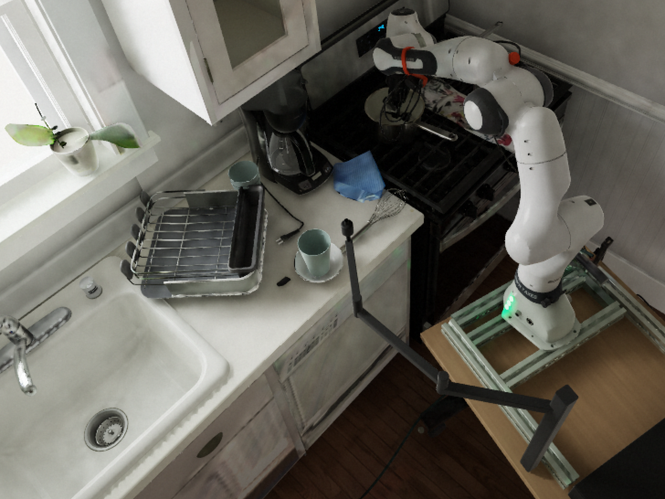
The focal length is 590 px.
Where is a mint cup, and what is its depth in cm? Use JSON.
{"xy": [310, 241], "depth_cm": 162.0}
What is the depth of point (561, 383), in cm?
155.9
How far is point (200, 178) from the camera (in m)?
1.898
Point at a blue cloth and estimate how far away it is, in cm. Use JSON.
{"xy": [350, 182], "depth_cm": 185.6}
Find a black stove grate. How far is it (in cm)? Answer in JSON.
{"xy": [456, 192], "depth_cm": 178.4}
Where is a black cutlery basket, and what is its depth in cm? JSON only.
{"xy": [242, 248], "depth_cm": 163.3}
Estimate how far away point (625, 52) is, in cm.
196.5
